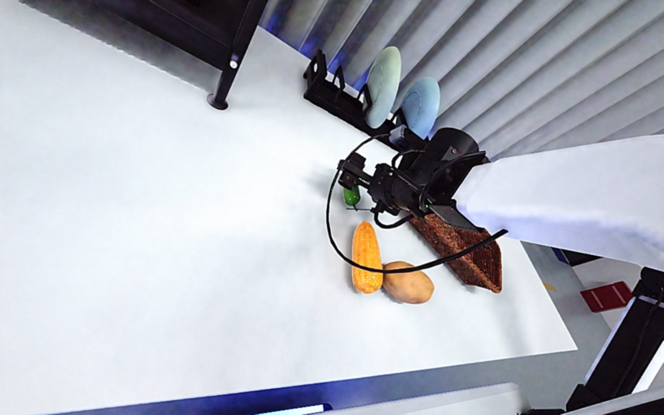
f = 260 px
Not the pixel distance, the real one: how far is the black dish rack at 334,106 from the light green plate at 383,87? Roughly is fine. Tell me briefly. -> Somewhere around 0.12m.
what is distance of the light blue plate at 422,101 to the camera
Roughly is fine. Tell me briefly. -> Looks like 0.68m.
Order the light green plate at 383,87 and pixel 272,366 by distance to the camera: which is closest? Tell me briefly. -> pixel 272,366
I need the actual distance from pixel 313,239 to the light blue plate at 422,101, not the on-screen one. Roughly is fine. Tell me briefly. -> ~0.50m
